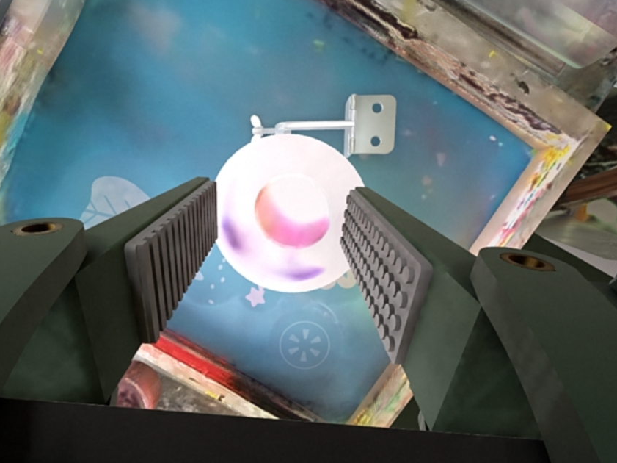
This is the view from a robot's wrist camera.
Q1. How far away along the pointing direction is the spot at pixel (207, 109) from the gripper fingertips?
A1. approximately 26.2 cm

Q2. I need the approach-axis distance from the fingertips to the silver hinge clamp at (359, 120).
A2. approximately 23.7 cm

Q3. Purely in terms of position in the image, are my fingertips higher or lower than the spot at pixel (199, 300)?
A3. higher

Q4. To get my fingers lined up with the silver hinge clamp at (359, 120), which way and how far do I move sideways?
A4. right by 7.5 cm

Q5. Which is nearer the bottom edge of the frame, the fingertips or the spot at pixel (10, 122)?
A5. the fingertips

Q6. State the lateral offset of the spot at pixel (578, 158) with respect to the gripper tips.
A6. right by 28.5 cm

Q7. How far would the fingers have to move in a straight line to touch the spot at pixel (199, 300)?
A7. approximately 27.2 cm

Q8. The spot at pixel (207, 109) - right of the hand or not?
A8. no

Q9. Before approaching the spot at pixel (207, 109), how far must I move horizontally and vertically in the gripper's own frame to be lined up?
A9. left by 8.3 cm and up by 4.2 cm

